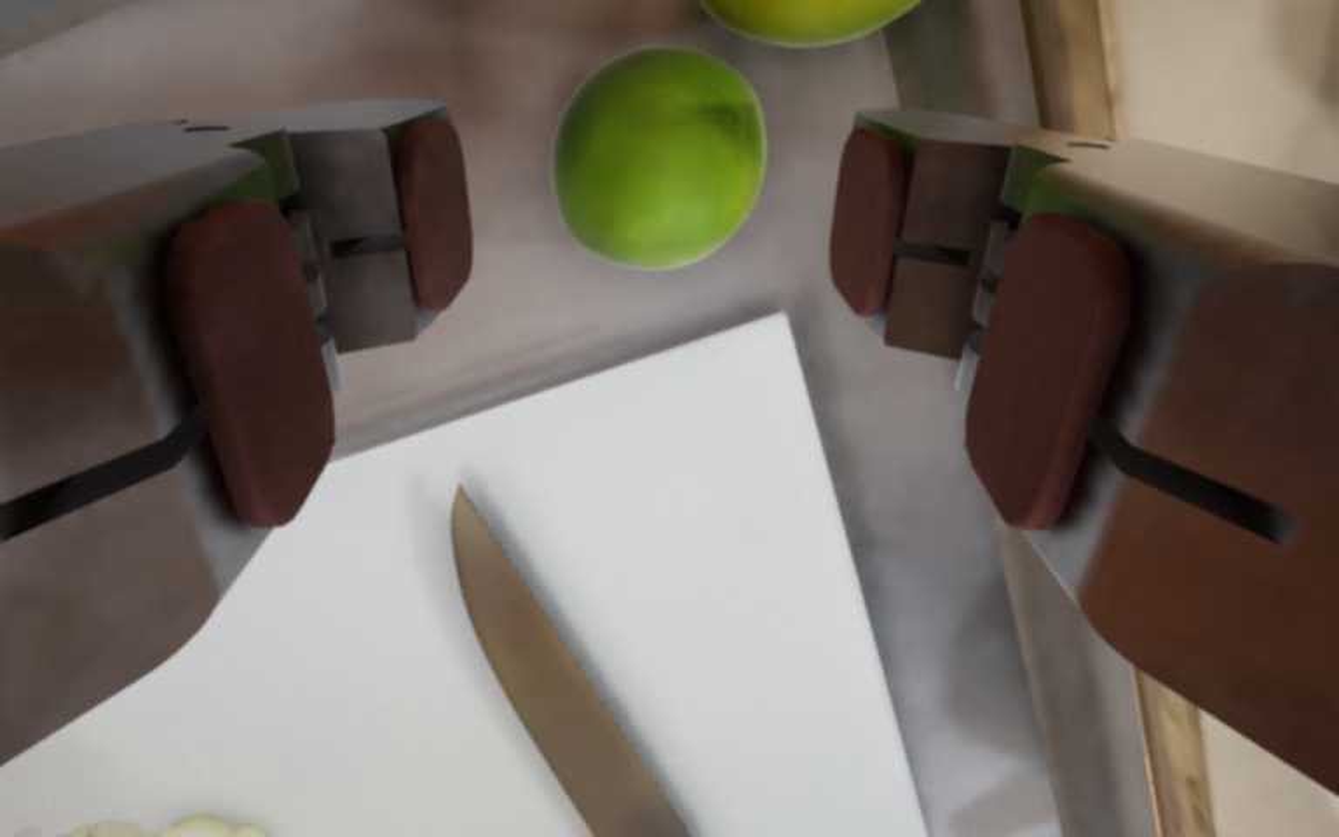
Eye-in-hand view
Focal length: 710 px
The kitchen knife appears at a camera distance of 10 inches.
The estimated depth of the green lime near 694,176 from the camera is 6 inches.
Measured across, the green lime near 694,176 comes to 2 inches.
